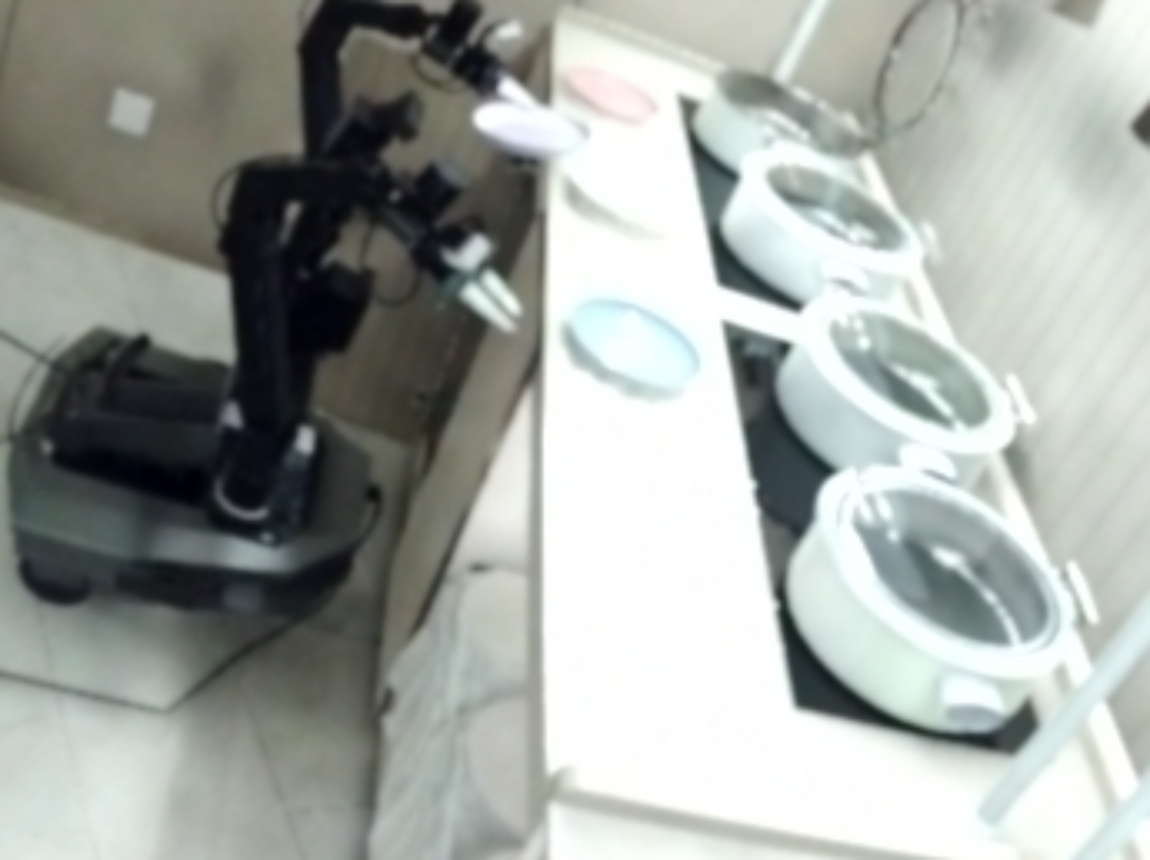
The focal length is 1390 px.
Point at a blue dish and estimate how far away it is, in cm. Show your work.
Pixel: (631, 345)
Edges: (570, 310), (699, 375)
Span in pixels = sqrt((699 - 570)**2 + (375 - 310)**2) = 144 px
Actual span ~ 19.7 cm
Distance = focal length * actual span / span in pixels = 1390 * 19.7 / 144 = 190.2 cm
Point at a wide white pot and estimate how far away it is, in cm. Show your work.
Pixel: (941, 405)
Edges: (794, 353), (993, 453)
Span in pixels = sqrt((993 - 794)**2 + (453 - 353)**2) = 223 px
Actual span ~ 30.7 cm
Distance = focal length * actual span / span in pixels = 1390 * 30.7 / 223 = 191.4 cm
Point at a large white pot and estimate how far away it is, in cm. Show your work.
Pixel: (985, 598)
Edges: (810, 530), (1042, 676)
Span in pixels = sqrt((1042 - 810)**2 + (676 - 530)**2) = 274 px
Actual span ~ 30.8 cm
Distance = focal length * actual span / span in pixels = 1390 * 30.8 / 274 = 156.2 cm
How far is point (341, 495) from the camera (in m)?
2.340
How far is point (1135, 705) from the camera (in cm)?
161.5
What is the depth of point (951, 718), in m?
1.444
